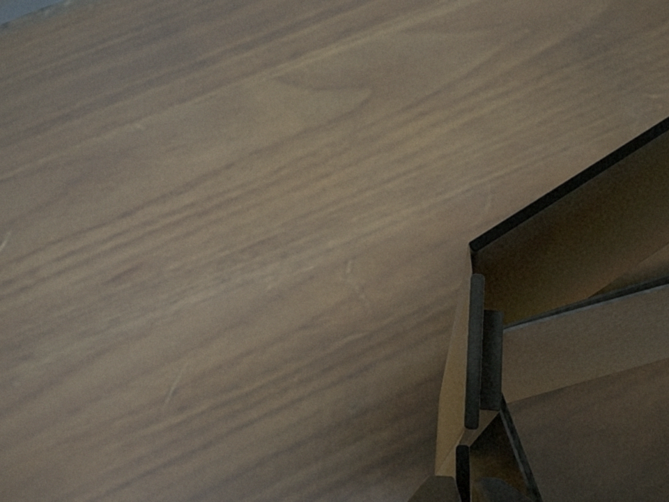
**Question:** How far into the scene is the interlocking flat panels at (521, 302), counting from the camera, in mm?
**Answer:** About 180 millimetres

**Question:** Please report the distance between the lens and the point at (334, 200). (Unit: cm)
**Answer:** About 26.3 centimetres

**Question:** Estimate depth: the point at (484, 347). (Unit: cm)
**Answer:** About 12.1 centimetres

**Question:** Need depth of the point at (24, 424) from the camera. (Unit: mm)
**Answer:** About 244 millimetres

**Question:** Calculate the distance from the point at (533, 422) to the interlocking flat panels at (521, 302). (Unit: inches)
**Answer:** About 2.7 inches

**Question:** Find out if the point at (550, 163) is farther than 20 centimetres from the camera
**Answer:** Yep

